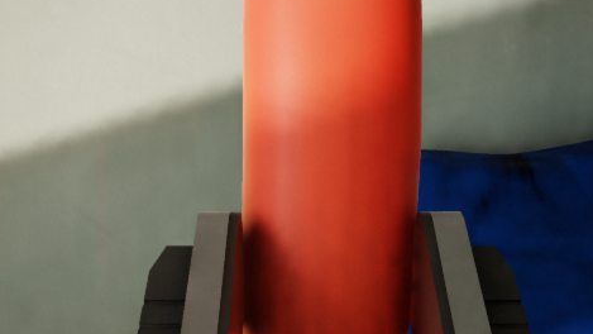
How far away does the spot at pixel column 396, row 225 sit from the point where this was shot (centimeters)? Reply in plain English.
In camera coordinates, the spot at pixel column 396, row 225 has a depth of 11.6 cm.
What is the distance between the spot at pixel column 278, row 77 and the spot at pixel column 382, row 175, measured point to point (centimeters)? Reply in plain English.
The Euclidean distance from the spot at pixel column 278, row 77 to the spot at pixel column 382, row 175 measures 2.3 cm.
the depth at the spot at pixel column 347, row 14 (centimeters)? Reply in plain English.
The distance between the lens and the spot at pixel column 347, row 14 is 10.8 cm.
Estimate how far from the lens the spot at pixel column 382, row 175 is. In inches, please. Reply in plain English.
The distance from the camera to the spot at pixel column 382, row 175 is 4.4 in.
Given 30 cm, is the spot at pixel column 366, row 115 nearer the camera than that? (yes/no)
Yes.
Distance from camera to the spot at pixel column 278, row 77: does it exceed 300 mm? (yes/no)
No.
